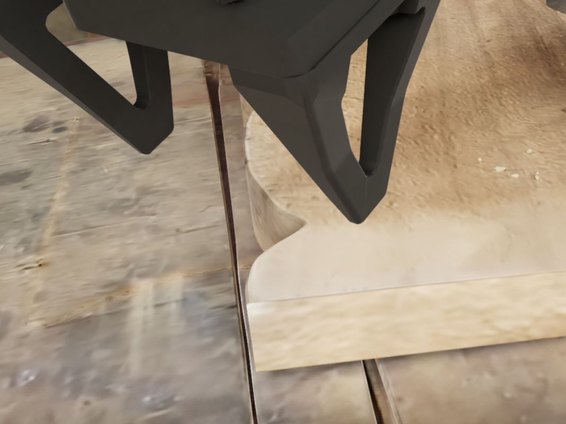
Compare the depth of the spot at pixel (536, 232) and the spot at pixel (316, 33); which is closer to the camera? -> The spot at pixel (316, 33).
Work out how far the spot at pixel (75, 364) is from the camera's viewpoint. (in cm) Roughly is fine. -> 34 cm.
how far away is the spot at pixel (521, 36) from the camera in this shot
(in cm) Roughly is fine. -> 48 cm.
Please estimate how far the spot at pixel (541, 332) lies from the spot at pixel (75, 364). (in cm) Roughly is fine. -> 16 cm.
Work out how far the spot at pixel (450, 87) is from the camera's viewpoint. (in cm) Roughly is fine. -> 43 cm.
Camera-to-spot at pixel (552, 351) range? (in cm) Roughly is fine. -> 31 cm.
